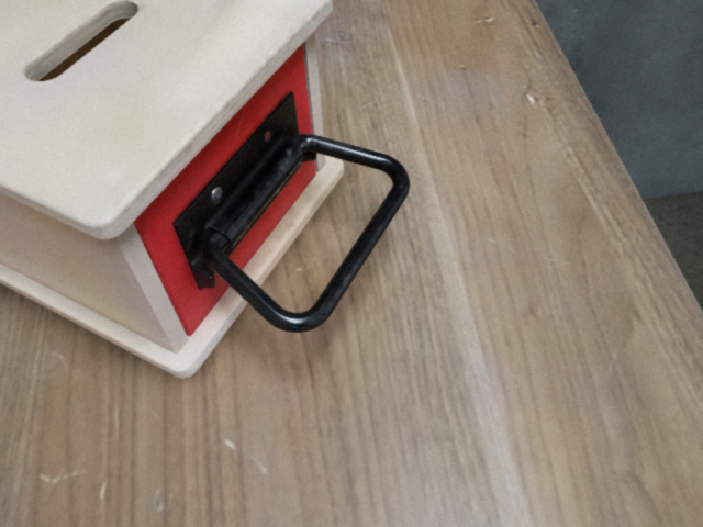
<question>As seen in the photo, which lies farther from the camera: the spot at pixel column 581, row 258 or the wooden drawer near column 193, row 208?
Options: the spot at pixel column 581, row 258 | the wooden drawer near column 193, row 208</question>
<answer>the spot at pixel column 581, row 258</answer>
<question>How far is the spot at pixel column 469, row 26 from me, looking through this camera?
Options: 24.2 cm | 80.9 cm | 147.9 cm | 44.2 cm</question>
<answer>44.2 cm</answer>
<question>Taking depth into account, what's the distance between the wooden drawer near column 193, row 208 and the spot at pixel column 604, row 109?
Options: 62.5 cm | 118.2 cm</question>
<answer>118.2 cm</answer>
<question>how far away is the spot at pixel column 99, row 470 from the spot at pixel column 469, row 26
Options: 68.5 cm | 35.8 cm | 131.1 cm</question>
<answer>35.8 cm</answer>
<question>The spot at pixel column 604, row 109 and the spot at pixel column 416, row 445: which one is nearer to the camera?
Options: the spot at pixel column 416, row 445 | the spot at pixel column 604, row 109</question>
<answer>the spot at pixel column 416, row 445</answer>
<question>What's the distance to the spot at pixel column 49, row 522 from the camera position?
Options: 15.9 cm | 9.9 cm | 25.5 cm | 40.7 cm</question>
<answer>25.5 cm</answer>
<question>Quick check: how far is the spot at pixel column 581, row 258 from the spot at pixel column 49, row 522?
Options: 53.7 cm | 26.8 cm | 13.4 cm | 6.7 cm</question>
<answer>26.8 cm</answer>
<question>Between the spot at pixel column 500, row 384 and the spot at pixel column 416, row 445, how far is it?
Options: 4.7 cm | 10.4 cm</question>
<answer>4.7 cm</answer>
